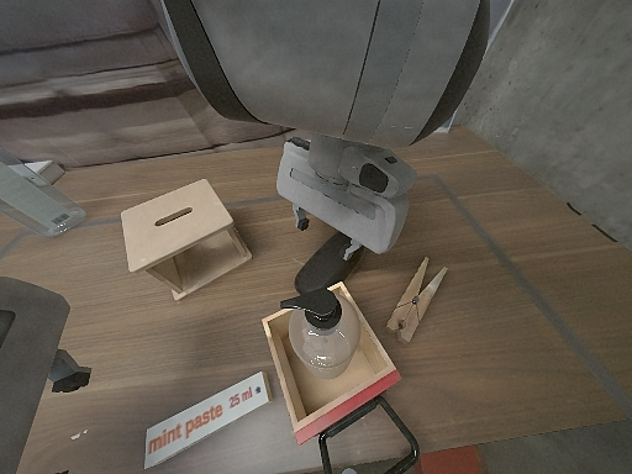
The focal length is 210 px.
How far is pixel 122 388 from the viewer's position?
11.38 inches

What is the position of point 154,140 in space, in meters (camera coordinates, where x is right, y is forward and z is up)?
(-0.475, 0.606, 0.286)

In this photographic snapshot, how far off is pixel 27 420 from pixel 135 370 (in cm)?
18.0

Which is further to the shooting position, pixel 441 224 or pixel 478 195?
pixel 478 195

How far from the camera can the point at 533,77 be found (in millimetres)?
498

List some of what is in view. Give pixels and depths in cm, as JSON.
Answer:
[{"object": "large clear pump bottle", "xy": [15, 185], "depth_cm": 40.2}, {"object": "small light wooden furniture", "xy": [167, 225], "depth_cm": 32.7}]

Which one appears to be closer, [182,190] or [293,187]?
[293,187]

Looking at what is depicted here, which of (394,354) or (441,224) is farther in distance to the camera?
(441,224)

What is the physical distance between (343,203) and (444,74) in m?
0.169

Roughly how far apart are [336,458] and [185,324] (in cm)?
28.3

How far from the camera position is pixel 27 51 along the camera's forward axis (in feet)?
1.306

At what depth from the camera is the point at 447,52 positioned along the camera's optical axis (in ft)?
0.318

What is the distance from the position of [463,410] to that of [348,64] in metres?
0.375

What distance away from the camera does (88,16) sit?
0.367 m

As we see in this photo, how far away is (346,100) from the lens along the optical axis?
115 millimetres

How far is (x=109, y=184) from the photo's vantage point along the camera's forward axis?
0.604 metres

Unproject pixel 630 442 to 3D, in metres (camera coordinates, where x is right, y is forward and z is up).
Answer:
(0.627, 0.410, -0.410)

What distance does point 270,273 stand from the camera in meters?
0.389
